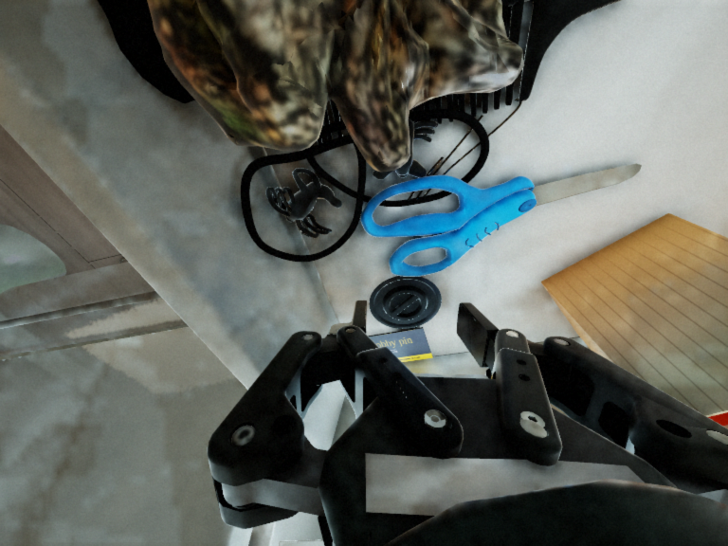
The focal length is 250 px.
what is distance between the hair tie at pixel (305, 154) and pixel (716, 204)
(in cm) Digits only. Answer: 21.7
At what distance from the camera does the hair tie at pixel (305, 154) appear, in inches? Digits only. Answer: 4.4
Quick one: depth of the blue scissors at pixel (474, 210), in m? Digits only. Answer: 0.133
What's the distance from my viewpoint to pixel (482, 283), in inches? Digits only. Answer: 6.7
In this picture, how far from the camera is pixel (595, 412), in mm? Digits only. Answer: 93
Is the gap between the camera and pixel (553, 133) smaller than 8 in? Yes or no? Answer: yes
